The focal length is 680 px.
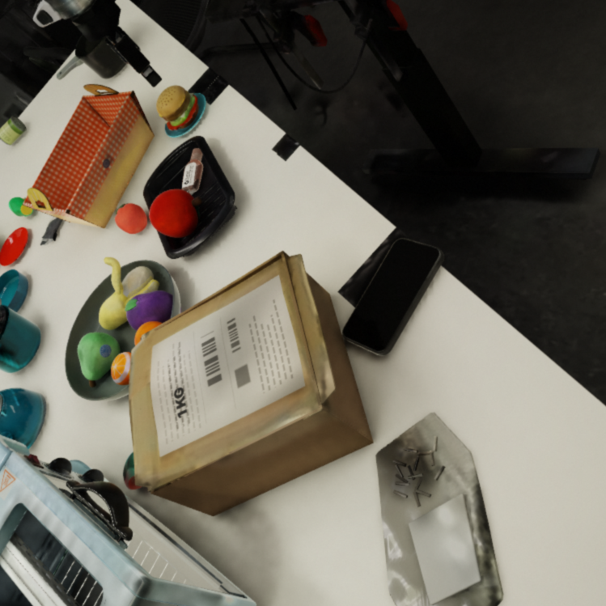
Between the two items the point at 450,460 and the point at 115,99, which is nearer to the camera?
the point at 450,460

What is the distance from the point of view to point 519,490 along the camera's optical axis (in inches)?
26.23

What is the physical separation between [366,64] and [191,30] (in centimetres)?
59.5

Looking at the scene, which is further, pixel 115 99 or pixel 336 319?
pixel 115 99

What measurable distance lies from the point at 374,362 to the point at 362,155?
4.670 ft

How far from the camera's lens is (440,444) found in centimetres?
73.1

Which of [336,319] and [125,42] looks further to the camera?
[125,42]

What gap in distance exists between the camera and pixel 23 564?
740 mm

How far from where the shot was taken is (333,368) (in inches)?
30.89

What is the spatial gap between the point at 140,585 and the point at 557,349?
1.164 metres

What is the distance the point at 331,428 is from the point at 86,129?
967 mm

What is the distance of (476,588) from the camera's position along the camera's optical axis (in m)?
0.644

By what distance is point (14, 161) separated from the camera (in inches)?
67.60

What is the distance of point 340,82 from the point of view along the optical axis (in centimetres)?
237.1

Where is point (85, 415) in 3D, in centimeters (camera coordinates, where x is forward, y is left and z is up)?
(110.0, 35.9, -18.5)

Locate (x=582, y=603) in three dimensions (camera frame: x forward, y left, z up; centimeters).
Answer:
(59.3, -24.3, -26.3)

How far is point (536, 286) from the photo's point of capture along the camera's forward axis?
161.7cm
